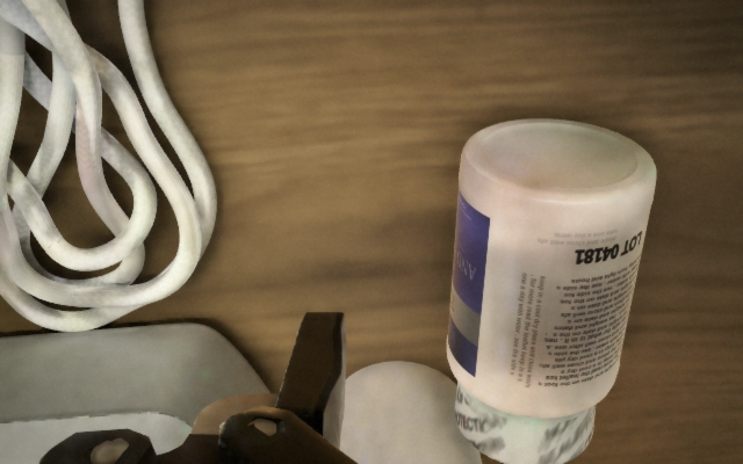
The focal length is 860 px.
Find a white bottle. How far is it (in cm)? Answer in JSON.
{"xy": [552, 210], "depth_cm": 18.6}
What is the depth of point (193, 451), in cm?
11.4
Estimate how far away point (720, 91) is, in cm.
21.9
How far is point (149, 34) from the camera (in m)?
0.218
